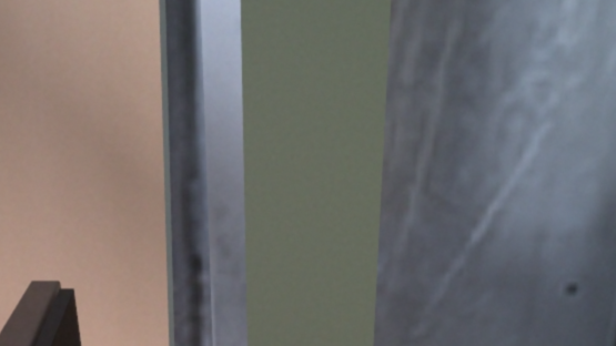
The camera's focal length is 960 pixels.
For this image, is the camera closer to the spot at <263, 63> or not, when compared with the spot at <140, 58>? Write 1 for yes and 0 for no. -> 1
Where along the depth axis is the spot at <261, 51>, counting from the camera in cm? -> 9.8 cm.
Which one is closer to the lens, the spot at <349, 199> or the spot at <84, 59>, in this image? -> The spot at <349, 199>.
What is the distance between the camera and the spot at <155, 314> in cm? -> 29.2 cm.
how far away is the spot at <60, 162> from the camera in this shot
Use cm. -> 27.0 cm.
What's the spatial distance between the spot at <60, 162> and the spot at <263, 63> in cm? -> 18.3 cm.
